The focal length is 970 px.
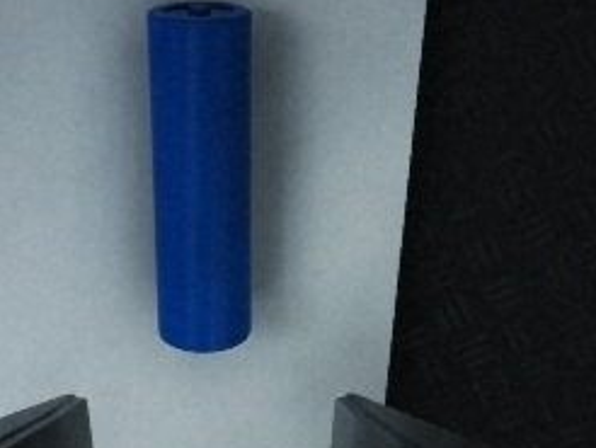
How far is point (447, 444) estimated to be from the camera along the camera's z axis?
0.08 m

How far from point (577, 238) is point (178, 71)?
0.07m

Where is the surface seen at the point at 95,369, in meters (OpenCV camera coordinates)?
(-0.034, 0.024, 0.160)

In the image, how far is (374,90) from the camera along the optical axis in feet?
0.48

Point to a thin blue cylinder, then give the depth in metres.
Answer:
(195,146), 0.131 metres

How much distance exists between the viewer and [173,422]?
6.50 inches

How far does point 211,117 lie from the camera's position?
13.0cm

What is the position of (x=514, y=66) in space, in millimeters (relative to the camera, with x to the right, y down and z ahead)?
(33, -24, 152)

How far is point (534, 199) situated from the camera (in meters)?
0.16

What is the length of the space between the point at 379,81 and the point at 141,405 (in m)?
0.07

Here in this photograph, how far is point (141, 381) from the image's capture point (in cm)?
16.2

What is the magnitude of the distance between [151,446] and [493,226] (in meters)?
0.07

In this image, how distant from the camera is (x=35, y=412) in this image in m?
0.10

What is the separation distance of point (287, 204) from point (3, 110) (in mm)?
45

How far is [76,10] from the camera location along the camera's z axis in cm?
13.8
